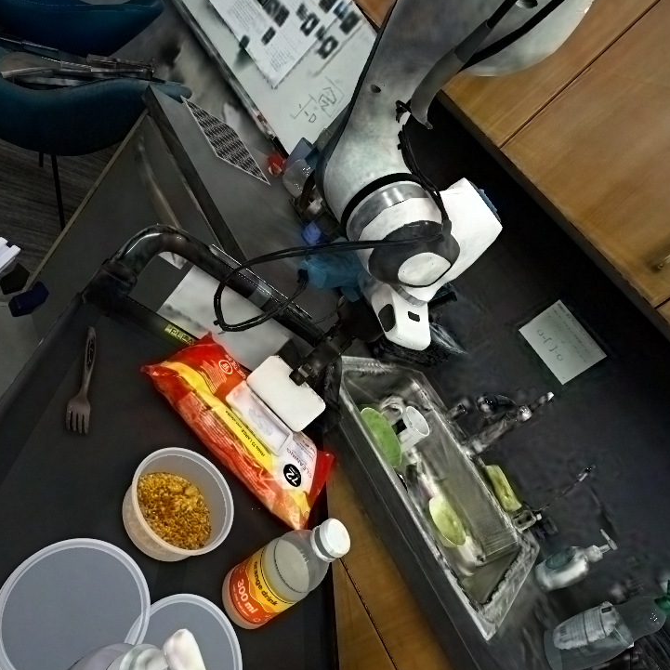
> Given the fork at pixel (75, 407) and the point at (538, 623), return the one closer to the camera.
the fork at pixel (75, 407)
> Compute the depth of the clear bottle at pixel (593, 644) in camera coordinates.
776 millimeters
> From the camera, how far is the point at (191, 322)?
808 millimeters
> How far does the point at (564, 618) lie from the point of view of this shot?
970 millimeters
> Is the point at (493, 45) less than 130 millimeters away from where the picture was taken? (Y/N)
N
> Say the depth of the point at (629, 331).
1119 millimeters
